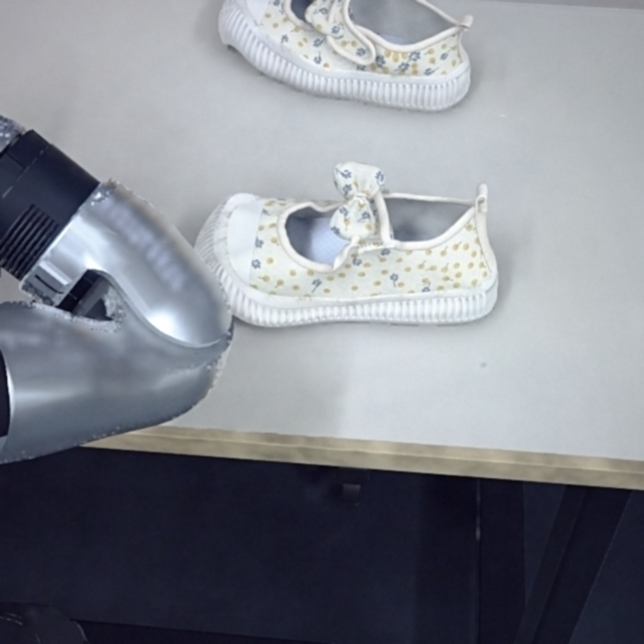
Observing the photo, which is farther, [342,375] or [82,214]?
[342,375]

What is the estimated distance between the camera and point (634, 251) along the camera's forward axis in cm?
81.4

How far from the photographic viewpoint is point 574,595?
37.75 inches

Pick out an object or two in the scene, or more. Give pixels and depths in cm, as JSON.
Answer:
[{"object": "cream floral shoe", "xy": [396, 266], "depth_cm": 73.5}]

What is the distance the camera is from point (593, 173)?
0.857 m

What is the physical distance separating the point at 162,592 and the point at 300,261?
860 millimetres

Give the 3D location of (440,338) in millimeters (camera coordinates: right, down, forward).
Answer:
(71, 10, 765)

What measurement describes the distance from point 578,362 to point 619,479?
0.077 m

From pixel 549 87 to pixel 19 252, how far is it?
467mm

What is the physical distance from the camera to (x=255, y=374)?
2.444 ft

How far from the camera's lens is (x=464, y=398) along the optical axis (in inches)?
29.07

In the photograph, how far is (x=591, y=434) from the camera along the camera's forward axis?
725mm

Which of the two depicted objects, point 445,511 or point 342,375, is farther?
point 445,511

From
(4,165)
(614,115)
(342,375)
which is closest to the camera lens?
(4,165)

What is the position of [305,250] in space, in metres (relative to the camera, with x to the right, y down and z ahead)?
(-0.010, -0.044, 0.788)

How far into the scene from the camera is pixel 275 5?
88.9 cm

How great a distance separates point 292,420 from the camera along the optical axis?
726mm

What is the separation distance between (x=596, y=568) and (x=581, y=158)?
295mm
